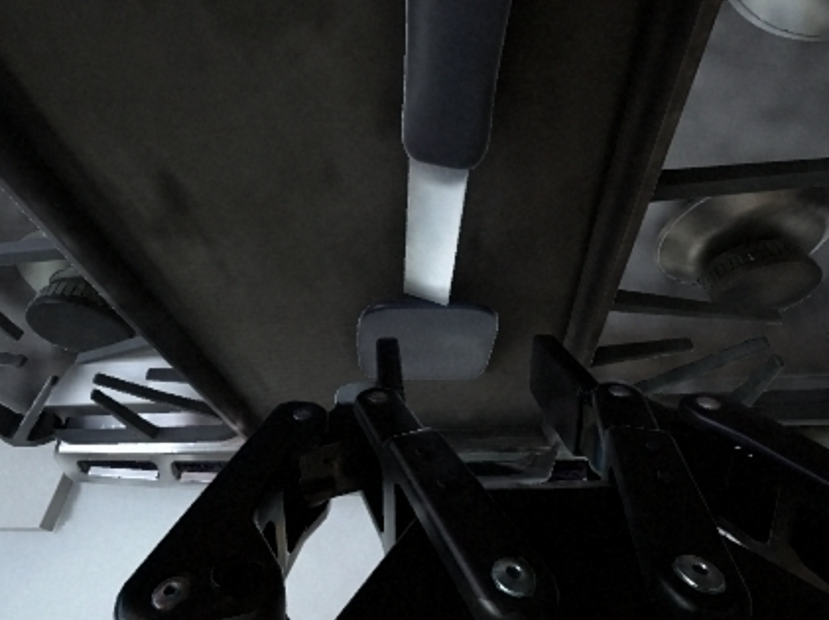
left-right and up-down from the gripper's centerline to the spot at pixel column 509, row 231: right: 2.5 cm, up: 4.0 cm
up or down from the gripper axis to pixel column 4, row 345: down
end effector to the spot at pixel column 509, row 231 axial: 3.6 cm
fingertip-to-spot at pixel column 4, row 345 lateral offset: left: 35.9 cm
